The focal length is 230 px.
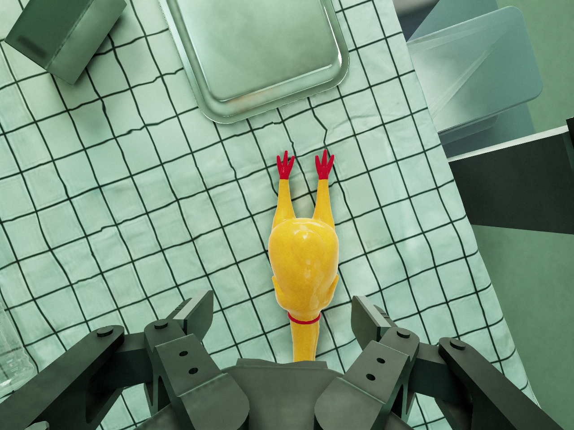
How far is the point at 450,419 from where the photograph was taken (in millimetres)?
81

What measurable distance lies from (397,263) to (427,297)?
0.206 ft

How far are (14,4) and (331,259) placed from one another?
1.480 ft

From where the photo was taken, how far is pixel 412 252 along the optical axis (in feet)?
0.912

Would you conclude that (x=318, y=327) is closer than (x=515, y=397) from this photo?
No

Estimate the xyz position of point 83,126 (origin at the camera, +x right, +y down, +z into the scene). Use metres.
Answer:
(-0.238, -0.103, 0.263)

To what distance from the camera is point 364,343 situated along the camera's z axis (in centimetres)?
11.5

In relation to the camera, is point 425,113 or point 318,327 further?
point 425,113

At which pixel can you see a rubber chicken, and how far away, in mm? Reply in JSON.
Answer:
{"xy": [294, 284], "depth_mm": 220}

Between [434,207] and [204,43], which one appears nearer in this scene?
[204,43]

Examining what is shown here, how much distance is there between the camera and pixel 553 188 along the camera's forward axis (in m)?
0.316

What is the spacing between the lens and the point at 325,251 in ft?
0.718

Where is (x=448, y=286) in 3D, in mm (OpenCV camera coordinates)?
(203, 90, 284)

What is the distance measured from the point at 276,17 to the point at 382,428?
0.332 meters

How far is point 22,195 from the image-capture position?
0.858 ft

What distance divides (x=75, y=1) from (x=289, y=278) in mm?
344

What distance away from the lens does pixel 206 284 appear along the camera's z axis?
27.5 centimetres

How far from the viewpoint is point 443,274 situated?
0.284m
